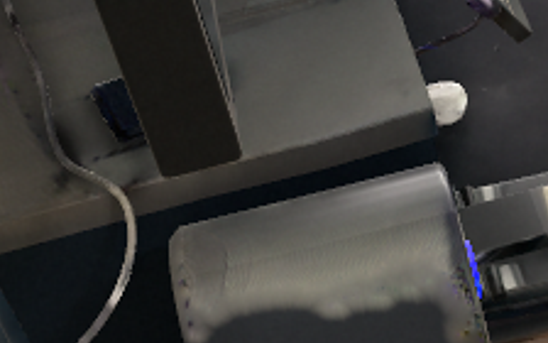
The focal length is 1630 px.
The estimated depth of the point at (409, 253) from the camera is 61.5 centimetres.
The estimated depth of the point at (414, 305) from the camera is 60.7 centimetres.
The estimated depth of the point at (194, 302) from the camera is 62.0 centimetres.
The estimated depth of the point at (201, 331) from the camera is 61.5 centimetres.
